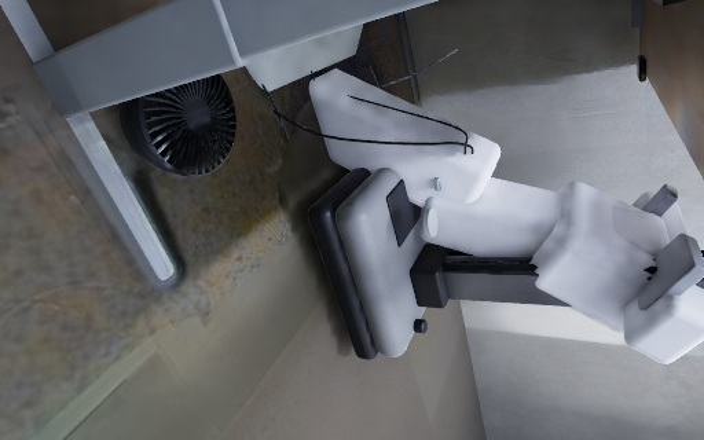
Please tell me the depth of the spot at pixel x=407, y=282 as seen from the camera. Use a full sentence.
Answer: The spot at pixel x=407, y=282 appears at a camera distance of 1162 mm.
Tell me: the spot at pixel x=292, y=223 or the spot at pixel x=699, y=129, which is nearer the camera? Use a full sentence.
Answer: The nearer to the camera, of the spot at pixel x=292, y=223 and the spot at pixel x=699, y=129, is the spot at pixel x=699, y=129.
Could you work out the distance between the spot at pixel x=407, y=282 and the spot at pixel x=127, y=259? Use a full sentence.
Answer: The real-world distance between the spot at pixel x=407, y=282 and the spot at pixel x=127, y=259 is approximately 718 mm.
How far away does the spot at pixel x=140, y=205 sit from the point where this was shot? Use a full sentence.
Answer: The camera sees the spot at pixel x=140, y=205 at a depth of 706 mm.
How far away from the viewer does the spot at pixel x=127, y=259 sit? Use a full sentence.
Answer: The depth of the spot at pixel x=127, y=259 is 682 mm.
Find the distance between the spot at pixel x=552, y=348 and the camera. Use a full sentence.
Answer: Along the camera's viewing axis, the spot at pixel x=552, y=348 is 2182 mm out.
